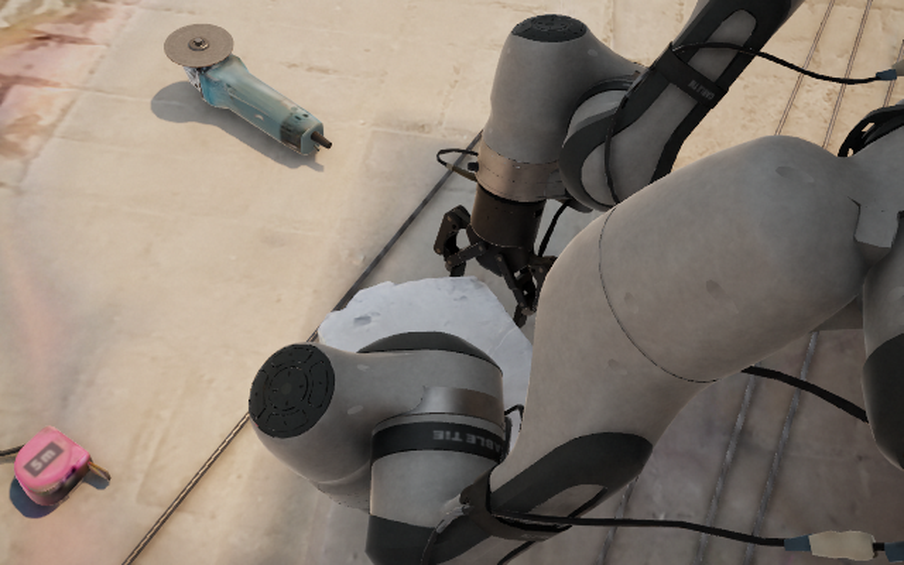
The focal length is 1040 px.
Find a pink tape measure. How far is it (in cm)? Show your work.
Position in the image: (36, 464)
Opposite edges: (38, 433), (70, 492)
Span in the image = sqrt((70 - 38)**2 + (492 - 433)**2) = 67 px
Real span ~ 7.3 cm
Distance = focal length * real span / span in the image = 1040 * 7.3 / 67 = 113.3 cm
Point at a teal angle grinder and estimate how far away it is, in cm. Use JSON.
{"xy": [304, 129], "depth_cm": 138.7}
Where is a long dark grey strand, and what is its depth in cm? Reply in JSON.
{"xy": [158, 526], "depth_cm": 104.7}
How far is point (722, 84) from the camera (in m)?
0.89
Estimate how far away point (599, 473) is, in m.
0.58
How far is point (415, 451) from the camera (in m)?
0.71
